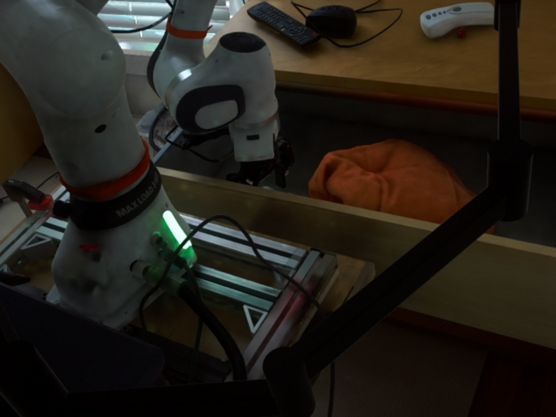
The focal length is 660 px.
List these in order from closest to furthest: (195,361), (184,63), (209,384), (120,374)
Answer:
(209,384), (120,374), (195,361), (184,63)

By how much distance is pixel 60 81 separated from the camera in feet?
2.092

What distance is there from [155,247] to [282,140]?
40.9 cm

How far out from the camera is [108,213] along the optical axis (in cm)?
82.7

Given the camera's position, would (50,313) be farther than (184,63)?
No

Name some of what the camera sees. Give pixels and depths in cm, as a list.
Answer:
- white remote control [432,29]: 119.2 cm
- black remote control [304,32]: 126.8 cm

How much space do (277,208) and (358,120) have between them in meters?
0.457

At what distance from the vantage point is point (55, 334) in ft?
2.241

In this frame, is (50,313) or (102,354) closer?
(102,354)

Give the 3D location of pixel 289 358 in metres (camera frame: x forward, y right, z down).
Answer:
(0.393, 0.007, 0.089)

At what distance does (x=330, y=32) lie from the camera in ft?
4.196

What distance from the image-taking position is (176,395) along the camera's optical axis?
41.8 centimetres

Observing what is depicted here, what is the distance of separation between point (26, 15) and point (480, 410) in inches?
49.60

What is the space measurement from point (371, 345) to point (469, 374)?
244 mm

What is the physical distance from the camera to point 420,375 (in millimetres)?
1564

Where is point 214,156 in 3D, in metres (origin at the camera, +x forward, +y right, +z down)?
(1.399, -0.135, -0.112)

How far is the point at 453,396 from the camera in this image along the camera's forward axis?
151.1 centimetres

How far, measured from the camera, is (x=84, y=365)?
2.121ft
